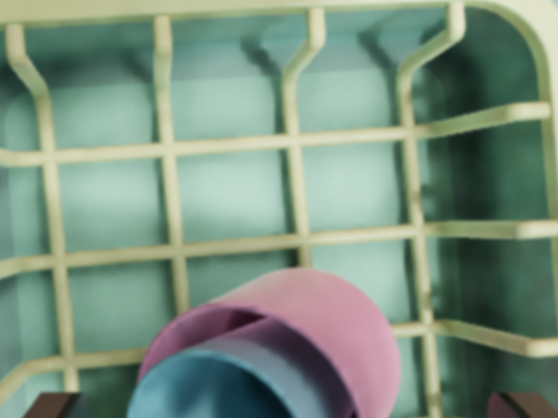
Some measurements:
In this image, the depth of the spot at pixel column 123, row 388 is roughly 20.5 centimetres.
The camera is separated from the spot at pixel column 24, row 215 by 20.2 centimetres.
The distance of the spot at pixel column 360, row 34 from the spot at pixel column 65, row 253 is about 9.2 centimetres.
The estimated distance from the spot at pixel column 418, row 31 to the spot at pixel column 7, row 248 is 11.7 centimetres.
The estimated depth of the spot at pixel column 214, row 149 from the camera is 20.3 centimetres.
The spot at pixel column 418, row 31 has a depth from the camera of 21.3 centimetres.
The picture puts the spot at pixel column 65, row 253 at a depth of 19.8 centimetres.
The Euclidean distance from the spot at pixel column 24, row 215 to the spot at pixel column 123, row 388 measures 4.9 centimetres.
